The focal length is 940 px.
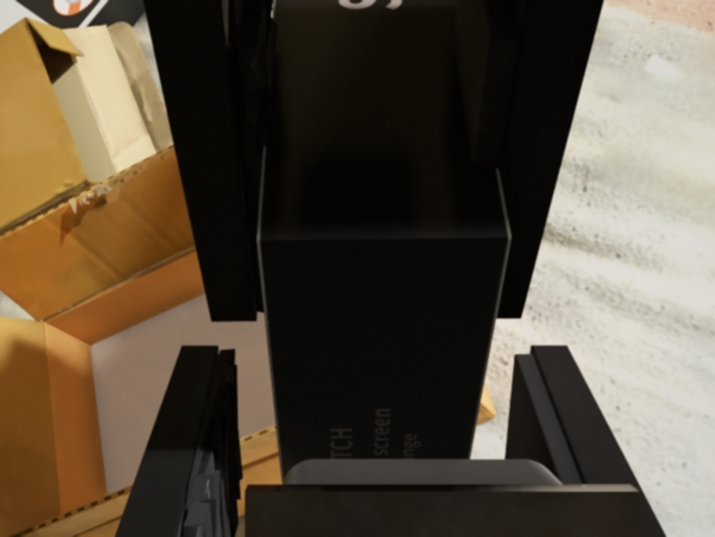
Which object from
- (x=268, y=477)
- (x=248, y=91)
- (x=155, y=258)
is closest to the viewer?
(x=248, y=91)

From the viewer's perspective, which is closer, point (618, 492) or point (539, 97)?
point (618, 492)

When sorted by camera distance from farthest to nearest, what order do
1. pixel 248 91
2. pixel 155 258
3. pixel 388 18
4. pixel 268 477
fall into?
pixel 155 258, pixel 268 477, pixel 388 18, pixel 248 91

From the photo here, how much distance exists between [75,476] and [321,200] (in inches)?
15.37

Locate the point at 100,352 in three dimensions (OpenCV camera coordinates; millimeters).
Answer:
(-141, 46, 510)

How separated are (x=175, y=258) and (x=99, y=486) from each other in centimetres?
12.2

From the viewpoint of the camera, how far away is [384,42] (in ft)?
0.43

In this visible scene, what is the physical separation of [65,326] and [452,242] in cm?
42.5

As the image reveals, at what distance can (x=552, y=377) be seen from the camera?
6.15 inches

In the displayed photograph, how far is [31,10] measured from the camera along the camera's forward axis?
0.64m

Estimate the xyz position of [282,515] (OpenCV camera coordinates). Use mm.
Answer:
(-5, 17, 64)

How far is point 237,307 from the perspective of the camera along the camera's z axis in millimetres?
131

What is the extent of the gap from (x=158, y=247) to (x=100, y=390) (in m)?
0.09

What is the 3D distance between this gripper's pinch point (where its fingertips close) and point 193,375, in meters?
0.04

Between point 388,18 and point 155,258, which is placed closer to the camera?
point 388,18

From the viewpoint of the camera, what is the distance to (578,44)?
0.10 metres

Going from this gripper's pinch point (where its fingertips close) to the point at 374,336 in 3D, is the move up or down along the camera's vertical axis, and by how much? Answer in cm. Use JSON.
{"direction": "up", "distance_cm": 1.8}

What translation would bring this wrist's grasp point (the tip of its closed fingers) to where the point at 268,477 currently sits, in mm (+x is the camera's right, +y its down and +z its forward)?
(-43, 68, 255)

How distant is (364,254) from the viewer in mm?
108

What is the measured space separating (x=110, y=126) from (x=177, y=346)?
0.504 feet

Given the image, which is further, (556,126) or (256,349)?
(256,349)

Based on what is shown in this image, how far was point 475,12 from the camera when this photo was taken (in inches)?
4.37

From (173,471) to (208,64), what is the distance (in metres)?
0.06

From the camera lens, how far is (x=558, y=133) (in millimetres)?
110

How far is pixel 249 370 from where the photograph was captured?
18.45 inches

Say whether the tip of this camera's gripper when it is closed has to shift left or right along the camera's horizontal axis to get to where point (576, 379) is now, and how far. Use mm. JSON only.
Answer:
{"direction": "right", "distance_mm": 33}

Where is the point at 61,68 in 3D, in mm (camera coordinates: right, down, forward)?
(-179, -121, 565)
